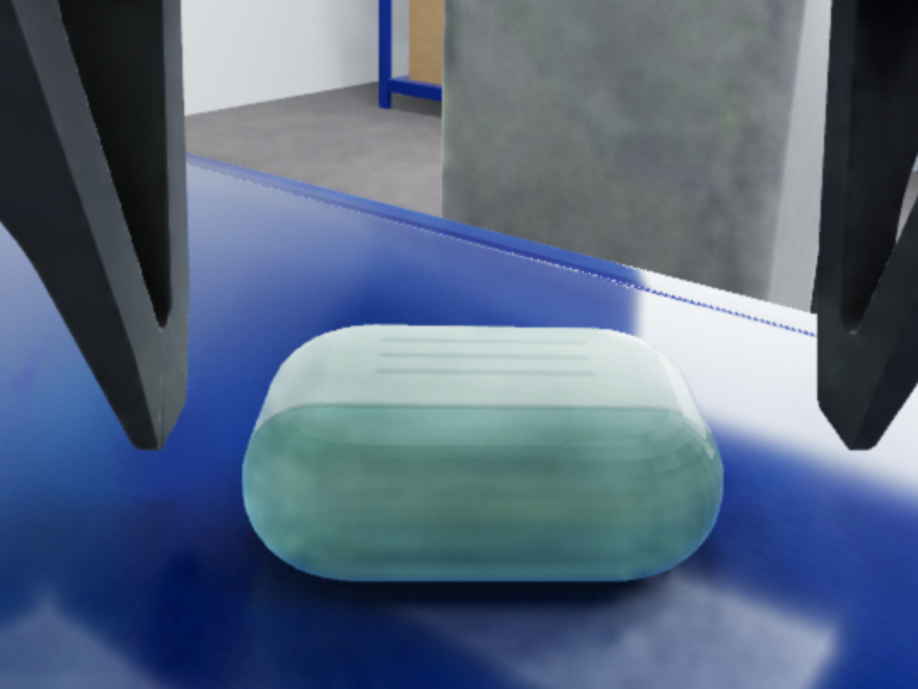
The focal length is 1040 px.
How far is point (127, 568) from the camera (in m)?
0.127
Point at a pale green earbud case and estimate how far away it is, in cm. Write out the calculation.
Position in the image: (371, 459)
Opposite edges: (246, 453), (720, 453)
Span in the image = 720 − 246 = 474 px
True span ≈ 5.7 cm
Depth = focal length × true span ÷ span in the image = 1040 × 5.7 ÷ 474 = 12.5 cm
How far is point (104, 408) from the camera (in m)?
0.165
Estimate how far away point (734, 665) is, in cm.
11.5
